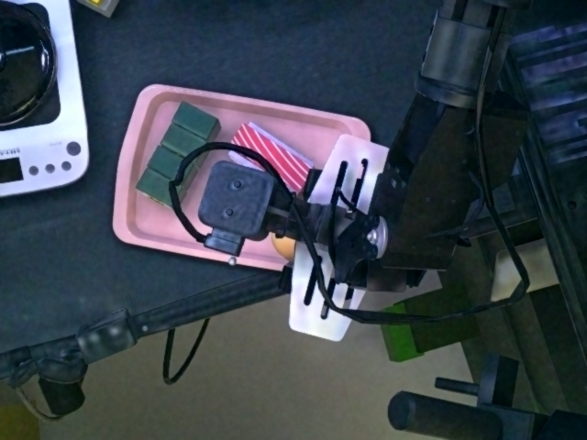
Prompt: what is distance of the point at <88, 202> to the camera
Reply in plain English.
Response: Close to 89.2cm.

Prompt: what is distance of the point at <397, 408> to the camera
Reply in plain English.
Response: Close to 58.2cm.

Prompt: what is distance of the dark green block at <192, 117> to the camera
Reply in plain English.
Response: Close to 86.0cm.

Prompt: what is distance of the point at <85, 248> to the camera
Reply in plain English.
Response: Close to 88.7cm.

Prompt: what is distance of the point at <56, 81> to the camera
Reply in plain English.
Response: Close to 87.2cm.

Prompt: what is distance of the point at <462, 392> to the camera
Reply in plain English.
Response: Close to 67.0cm.

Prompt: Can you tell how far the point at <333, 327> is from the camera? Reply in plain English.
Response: About 71.5cm.

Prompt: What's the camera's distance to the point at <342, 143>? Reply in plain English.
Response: The camera is 71.8cm from the point at <342, 143>.

